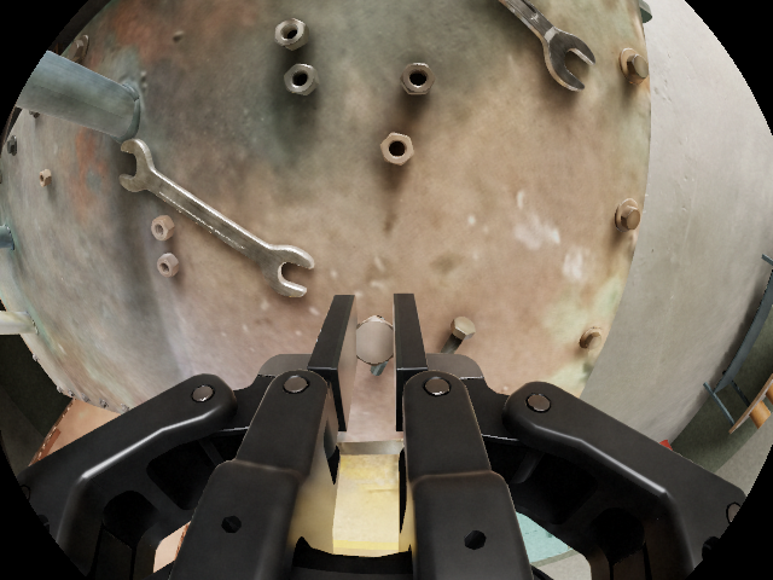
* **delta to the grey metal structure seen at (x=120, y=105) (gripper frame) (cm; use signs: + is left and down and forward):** [+15.0, -11.1, +4.2]
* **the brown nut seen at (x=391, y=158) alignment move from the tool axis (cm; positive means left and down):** [-0.6, -5.5]
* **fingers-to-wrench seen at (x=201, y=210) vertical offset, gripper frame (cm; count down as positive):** -3.5
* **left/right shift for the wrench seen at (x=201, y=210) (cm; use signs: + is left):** +10.4
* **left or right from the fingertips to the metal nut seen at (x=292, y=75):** left
